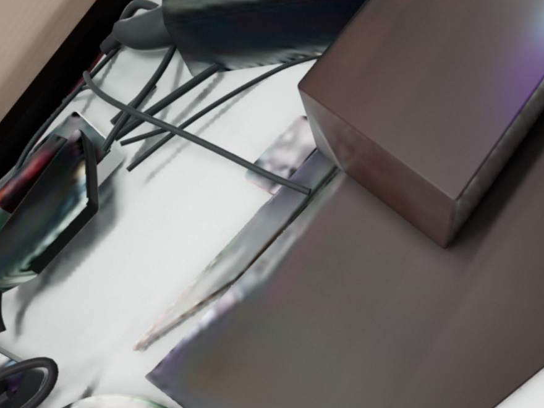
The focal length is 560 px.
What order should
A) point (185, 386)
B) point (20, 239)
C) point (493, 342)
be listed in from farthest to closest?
point (20, 239)
point (185, 386)
point (493, 342)

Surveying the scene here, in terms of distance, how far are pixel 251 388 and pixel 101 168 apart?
156 mm

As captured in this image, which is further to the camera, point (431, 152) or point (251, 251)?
point (251, 251)

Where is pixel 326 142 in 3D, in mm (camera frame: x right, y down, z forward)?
(27, -30, 276)

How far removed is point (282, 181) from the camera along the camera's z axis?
11.82 inches

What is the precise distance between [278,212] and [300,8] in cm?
10.8

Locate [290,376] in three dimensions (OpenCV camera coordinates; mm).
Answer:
(9, 82, 265)

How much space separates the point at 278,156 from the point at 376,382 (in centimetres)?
13.0

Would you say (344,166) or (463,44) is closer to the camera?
(463,44)

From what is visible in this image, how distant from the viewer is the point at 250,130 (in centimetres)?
32.8

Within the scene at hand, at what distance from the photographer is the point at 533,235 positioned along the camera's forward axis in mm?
263

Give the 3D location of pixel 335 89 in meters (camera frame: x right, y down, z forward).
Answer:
(0.027, -0.049, 0.240)

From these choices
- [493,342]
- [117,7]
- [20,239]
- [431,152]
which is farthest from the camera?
[117,7]

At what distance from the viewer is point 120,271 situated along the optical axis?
31.4 centimetres

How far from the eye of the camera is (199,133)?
33.6 cm

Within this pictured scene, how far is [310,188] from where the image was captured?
0.297 m

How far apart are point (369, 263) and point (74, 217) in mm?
157

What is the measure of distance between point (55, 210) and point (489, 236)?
22.3 centimetres

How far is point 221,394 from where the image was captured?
0.883 ft

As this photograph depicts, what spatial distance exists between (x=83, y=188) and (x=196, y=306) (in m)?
0.089

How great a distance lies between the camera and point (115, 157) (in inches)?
13.11

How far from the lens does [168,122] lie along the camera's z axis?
13.55 inches

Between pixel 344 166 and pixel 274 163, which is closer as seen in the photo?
pixel 344 166
